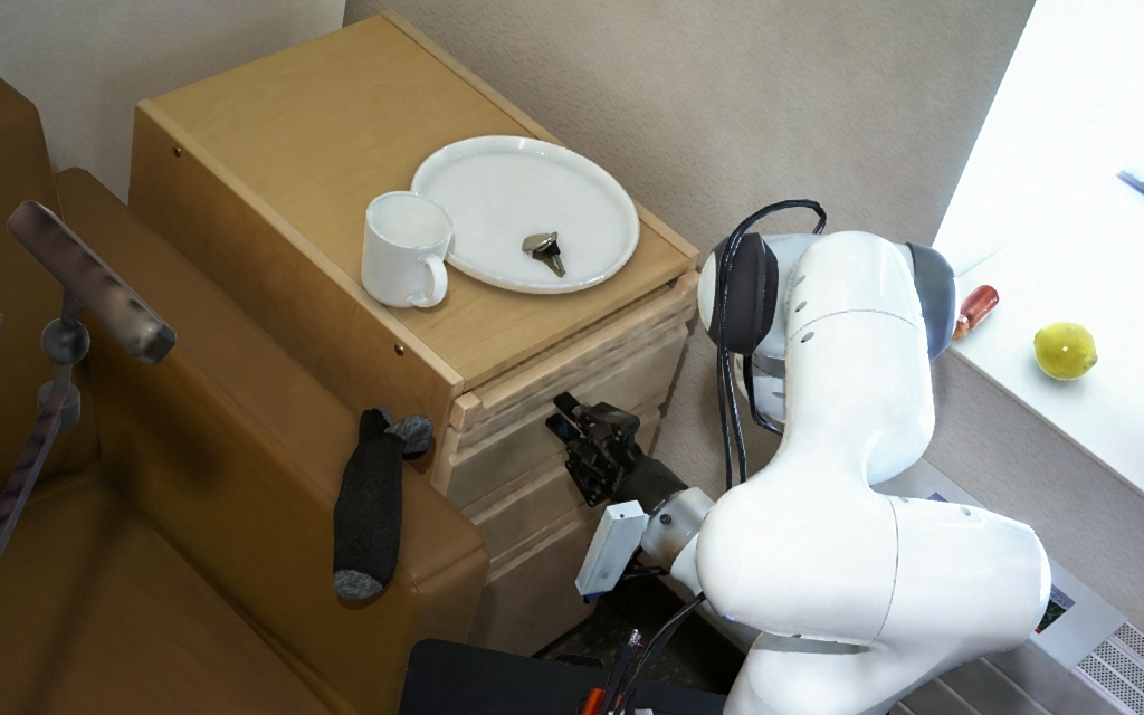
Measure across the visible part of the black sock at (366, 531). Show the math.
Actual span ≈ 18.5 cm
Opposite edges: (347, 599), (397, 422)
Span in the image = √((397 − 347)² + (599 − 422)²) = 184 px
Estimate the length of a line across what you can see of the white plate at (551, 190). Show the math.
Actual span ≈ 26.6 cm
Opposite edges: (411, 186), (637, 243)
Span in the image = √((637 − 411)² + (243 − 186)²) = 233 px
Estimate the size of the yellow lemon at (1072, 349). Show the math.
Actual span ≈ 6.8 cm
Opposite edges: (1034, 349), (1098, 349)
Span in the image = 1098 − 1034 = 64 px
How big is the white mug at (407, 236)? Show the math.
Actual span ≈ 12.3 cm
Opposite edges: (402, 307), (411, 192)
Span in the image = √((411 − 402)² + (307 − 192)²) = 115 px
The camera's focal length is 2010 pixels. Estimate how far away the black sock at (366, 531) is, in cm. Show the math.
Distance from the camera = focal length × actual span / span in the image = 2010 × 18.5 / 184 = 202.1 cm
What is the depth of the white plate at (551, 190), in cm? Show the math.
Distance from the camera = focal length × actual span / span in the image = 2010 × 26.6 / 233 = 229.5 cm
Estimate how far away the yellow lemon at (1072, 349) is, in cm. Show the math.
Distance from the camera = focal length × actual span / span in the image = 2010 × 6.8 / 64 = 213.6 cm
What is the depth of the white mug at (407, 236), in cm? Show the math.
Distance from the camera = focal length × actual span / span in the image = 2010 × 12.3 / 115 = 215.0 cm
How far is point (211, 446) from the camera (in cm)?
210.8
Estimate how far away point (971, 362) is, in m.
2.217
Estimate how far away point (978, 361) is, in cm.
221.8
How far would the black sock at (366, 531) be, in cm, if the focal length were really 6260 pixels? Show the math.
Distance from the camera = focal length × actual span / span in the image = 6260 × 18.5 / 184 = 629.4 cm
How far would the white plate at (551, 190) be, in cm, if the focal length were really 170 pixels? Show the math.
Distance from the camera = focal length × actual span / span in the image = 170 × 26.6 / 233 = 19.4 cm
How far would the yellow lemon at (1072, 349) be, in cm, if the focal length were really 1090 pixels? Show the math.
Distance from the camera = focal length × actual span / span in the image = 1090 × 6.8 / 64 = 115.8 cm
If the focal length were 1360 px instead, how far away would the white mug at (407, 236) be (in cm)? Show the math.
Distance from the camera = focal length × actual span / span in the image = 1360 × 12.3 / 115 = 145.5 cm
